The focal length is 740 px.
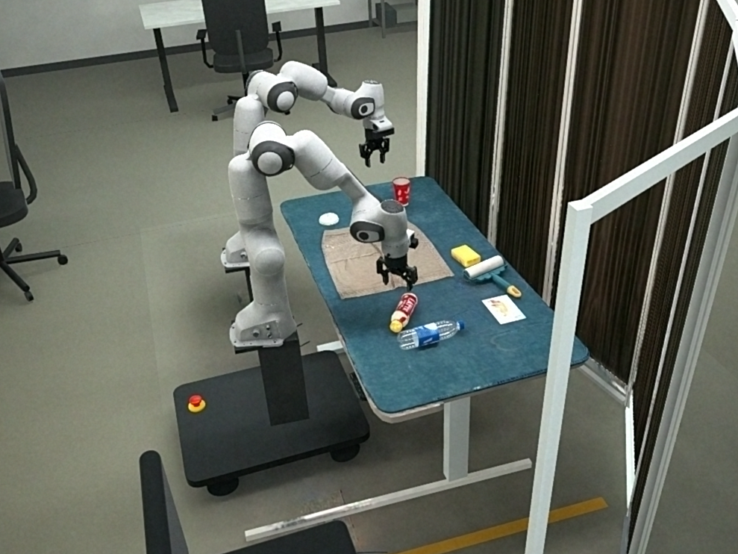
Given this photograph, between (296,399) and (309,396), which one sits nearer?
(296,399)

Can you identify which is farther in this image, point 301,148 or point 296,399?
point 296,399

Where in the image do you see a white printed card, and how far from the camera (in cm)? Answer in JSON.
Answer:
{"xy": [510, 313], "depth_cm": 250.5}

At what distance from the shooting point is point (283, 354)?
8.104 feet

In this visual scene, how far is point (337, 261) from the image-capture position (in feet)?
9.283

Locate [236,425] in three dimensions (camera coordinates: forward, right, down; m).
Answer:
(2.919, -0.525, 0.588)

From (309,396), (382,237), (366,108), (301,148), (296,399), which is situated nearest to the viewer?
(301,148)

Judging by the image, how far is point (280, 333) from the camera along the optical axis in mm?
2416

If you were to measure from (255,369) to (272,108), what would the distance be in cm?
119.4

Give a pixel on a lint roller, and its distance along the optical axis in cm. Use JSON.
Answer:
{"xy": [484, 269], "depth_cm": 268.6}

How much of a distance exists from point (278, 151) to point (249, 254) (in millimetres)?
358

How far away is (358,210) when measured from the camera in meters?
2.309

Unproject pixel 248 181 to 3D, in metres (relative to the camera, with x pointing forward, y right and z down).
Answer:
(2.128, -0.348, -0.276)

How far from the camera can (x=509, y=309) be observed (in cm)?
252.7

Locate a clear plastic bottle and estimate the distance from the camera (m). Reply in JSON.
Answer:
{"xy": [448, 331], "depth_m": 2.377}

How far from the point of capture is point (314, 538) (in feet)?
6.706

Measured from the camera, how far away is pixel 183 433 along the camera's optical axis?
2.899 meters

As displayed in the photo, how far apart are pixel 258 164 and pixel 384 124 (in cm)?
95.6

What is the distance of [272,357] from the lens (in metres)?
2.467

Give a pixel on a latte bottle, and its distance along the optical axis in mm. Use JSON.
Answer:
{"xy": [408, 304], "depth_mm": 2498}

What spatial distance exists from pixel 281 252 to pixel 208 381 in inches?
45.09
